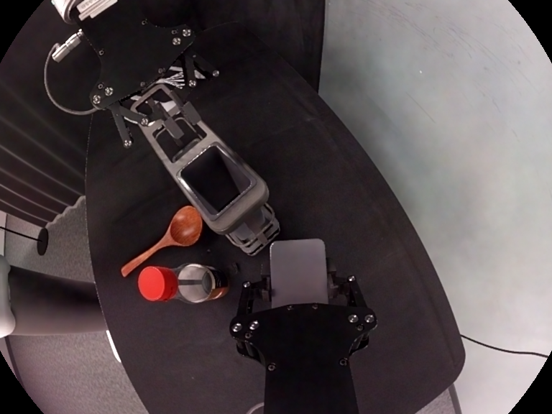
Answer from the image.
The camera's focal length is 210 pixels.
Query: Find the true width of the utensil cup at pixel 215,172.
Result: Somewhere near 5.0 centimetres.
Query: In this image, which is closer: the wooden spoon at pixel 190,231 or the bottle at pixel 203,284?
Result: That's the bottle.
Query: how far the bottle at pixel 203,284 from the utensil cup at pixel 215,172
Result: About 12.2 centimetres apart.
